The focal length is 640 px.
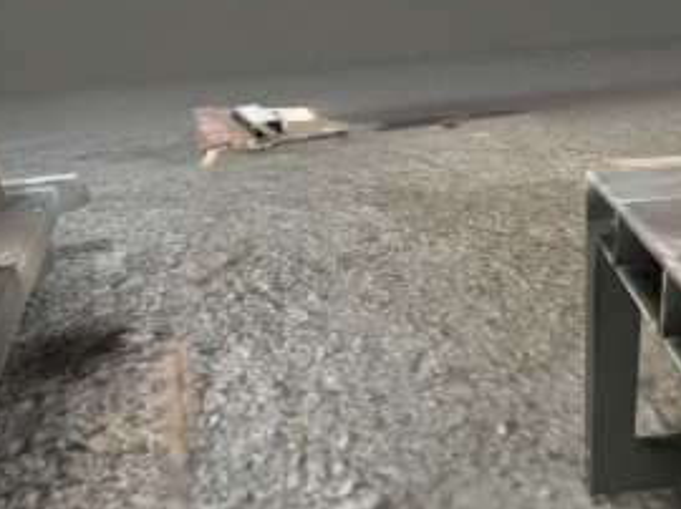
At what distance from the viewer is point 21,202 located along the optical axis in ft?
2.609

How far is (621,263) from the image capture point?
0.225 metres

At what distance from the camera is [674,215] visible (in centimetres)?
20.1

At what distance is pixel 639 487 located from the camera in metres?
0.304
